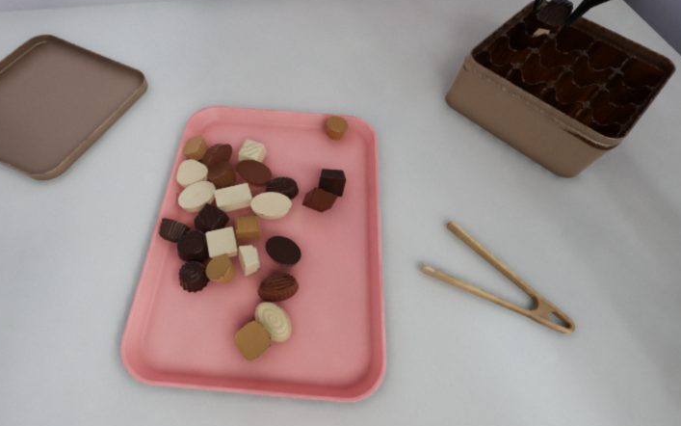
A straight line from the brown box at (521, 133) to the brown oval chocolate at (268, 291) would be 34.6 cm long.
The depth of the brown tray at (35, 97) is 35.9 cm.
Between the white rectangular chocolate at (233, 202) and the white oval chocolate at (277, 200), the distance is 4.5 cm.
